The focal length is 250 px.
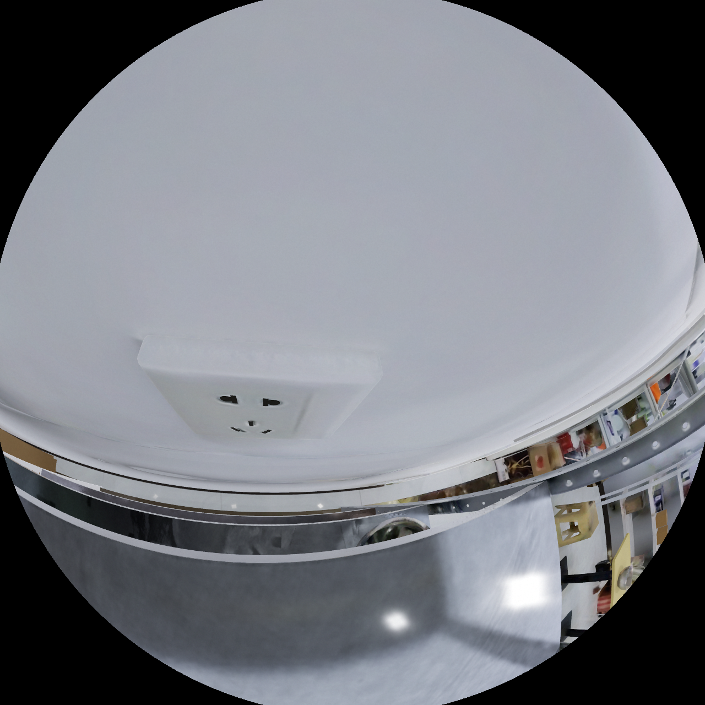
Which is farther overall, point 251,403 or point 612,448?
point 612,448

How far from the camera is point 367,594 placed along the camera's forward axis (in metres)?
0.150

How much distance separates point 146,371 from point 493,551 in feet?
1.163

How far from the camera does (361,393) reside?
3.70 inches

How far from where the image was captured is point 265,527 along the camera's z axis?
427 millimetres

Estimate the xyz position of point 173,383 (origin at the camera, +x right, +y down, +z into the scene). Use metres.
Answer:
(-0.063, 0.011, 0.072)

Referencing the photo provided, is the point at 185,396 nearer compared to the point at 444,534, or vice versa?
the point at 185,396

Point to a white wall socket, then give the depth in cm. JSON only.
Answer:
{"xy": [219, 404], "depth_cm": 8.9}

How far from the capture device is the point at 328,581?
0.151m

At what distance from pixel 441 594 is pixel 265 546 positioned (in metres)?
0.404

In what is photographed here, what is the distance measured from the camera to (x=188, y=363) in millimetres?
65

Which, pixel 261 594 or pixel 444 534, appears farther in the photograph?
pixel 444 534

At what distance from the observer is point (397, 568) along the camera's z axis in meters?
0.171

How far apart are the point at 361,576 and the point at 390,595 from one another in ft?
0.124

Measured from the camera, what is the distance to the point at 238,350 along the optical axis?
0.073 meters

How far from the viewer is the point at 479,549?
0.644 feet

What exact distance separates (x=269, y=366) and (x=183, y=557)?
8.21 inches

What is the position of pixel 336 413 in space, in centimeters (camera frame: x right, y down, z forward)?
(-0.7, 2.7, 11.0)
